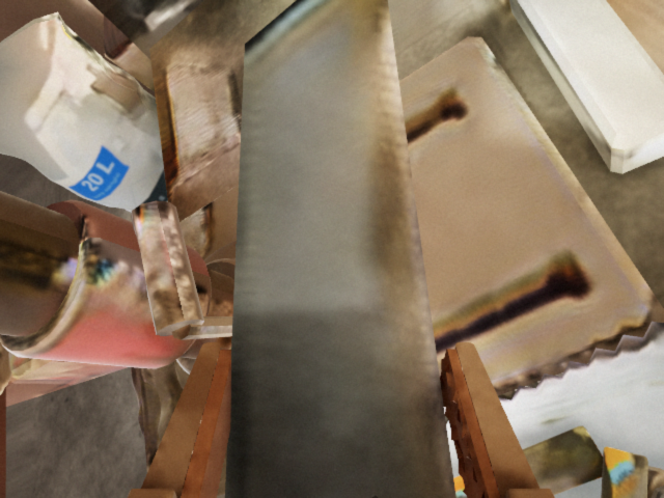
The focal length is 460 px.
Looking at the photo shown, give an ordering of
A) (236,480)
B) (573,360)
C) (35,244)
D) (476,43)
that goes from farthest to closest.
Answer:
1. (476,43)
2. (573,360)
3. (35,244)
4. (236,480)

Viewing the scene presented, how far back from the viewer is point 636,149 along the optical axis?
0.222 metres

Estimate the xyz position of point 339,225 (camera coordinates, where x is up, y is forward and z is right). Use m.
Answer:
(0.005, 0.104, 0.002)

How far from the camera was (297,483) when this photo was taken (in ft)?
0.330

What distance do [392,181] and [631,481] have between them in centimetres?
16.7

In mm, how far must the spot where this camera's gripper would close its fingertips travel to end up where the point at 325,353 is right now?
7

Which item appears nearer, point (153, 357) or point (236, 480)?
point (236, 480)

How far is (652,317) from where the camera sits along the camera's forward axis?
0.181 m

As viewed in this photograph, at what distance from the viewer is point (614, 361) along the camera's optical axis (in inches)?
7.14

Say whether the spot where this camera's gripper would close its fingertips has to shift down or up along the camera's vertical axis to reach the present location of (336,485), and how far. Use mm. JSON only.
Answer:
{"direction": "down", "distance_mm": 25}

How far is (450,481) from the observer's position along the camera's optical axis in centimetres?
10.2

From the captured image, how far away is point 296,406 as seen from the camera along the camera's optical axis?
0.102 m

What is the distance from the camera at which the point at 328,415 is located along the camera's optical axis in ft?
0.334

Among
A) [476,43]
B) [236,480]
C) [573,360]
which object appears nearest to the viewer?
[236,480]

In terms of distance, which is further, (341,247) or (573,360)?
(573,360)

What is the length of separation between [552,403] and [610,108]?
0.144 metres

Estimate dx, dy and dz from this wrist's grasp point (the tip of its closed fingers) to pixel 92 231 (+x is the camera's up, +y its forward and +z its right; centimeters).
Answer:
(3.3, 5.4, -8.6)

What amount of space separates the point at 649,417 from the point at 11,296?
9.82 inches

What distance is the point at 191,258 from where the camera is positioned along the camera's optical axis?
0.206 metres

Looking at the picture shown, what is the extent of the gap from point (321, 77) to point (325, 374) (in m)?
0.068

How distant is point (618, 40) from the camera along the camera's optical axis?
9.16 inches

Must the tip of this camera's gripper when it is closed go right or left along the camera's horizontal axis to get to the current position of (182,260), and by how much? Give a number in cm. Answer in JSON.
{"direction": "left", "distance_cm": 5.9}

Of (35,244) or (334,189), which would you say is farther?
(35,244)

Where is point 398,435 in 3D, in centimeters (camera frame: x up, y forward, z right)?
(-4.2, 10.2, 1.5)

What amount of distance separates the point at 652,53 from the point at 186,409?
29.8cm

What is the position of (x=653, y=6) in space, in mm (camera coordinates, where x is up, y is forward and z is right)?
(138, 262, 183)

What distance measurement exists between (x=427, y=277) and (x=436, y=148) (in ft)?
0.234
